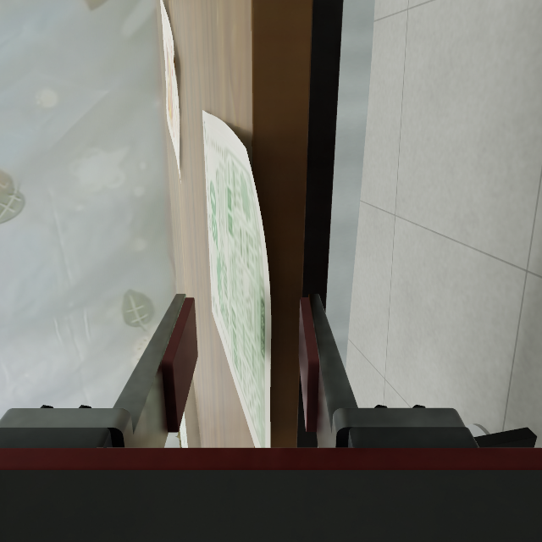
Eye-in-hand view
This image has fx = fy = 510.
the torn printed paper at column 174, row 106 depth value = 48.4 centimeters
deeper of the green printed paper at column 239, row 309 and the spot at pixel column 62, row 491 = the green printed paper at column 239, row 309
the spot at pixel column 362, row 357 camera depth = 201.4 centimeters
